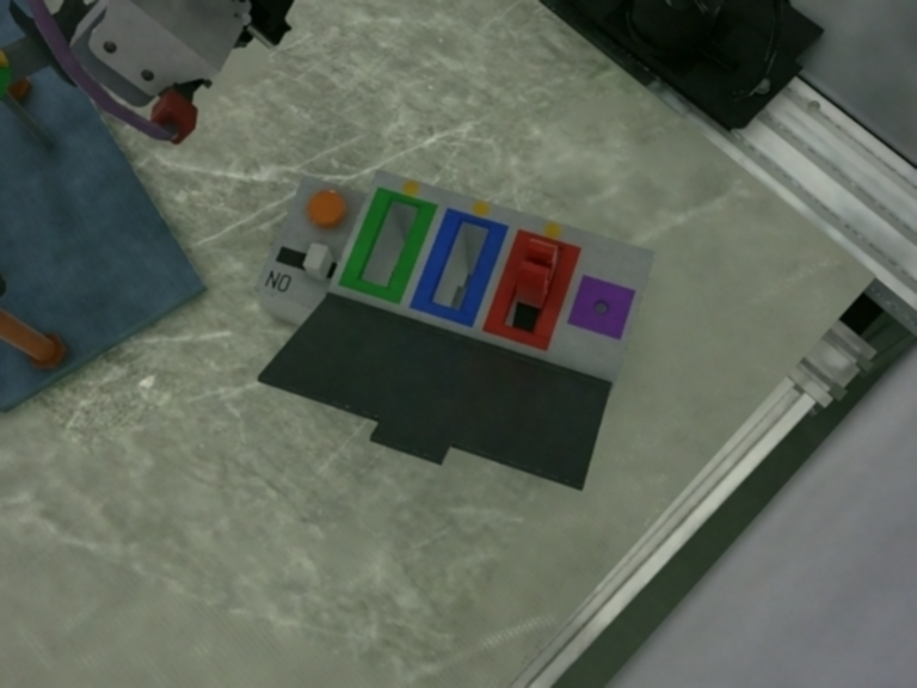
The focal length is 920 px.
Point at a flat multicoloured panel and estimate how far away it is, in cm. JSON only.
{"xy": [445, 339], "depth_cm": 55.8}
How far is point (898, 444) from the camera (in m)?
0.46
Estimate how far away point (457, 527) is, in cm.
63.1
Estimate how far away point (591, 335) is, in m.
0.56
